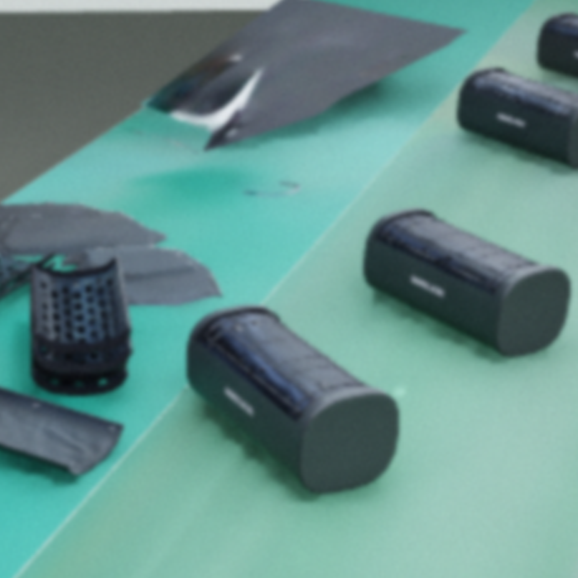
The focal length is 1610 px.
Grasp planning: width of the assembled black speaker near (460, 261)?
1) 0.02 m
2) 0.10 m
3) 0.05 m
2)
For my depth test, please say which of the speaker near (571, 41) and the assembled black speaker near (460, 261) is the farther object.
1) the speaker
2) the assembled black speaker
1)
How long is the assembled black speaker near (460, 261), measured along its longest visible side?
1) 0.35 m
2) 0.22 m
2)
